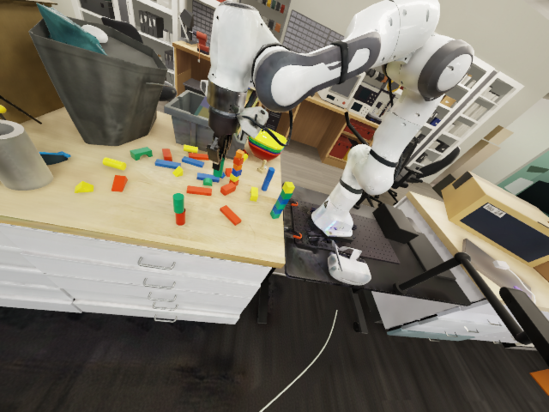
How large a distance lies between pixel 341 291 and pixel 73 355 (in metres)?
1.772

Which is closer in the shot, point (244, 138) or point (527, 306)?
point (527, 306)

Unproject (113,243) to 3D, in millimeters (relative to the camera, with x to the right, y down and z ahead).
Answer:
(-480, 111, 545)

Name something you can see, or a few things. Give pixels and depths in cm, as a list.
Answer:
- dark grey container [123, 102]: 65.8 cm
- cabinet drawer [81, 248]: 56.4 cm

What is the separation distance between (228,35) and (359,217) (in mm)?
1089

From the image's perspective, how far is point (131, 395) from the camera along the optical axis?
87.8cm

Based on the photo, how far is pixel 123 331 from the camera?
3.339 feet

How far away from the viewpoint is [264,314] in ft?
3.995

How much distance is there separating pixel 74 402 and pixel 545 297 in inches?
96.89

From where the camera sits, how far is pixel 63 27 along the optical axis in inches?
21.49

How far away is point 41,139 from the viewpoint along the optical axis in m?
0.650

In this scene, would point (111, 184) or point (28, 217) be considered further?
point (111, 184)

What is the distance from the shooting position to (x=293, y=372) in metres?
1.140

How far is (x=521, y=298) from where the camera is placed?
392 mm

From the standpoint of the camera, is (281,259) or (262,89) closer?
(262,89)

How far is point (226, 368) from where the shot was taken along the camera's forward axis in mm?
1052

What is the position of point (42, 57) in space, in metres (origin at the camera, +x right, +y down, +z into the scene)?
(-0.670, -0.430, 0.527)

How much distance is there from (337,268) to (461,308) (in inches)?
35.60
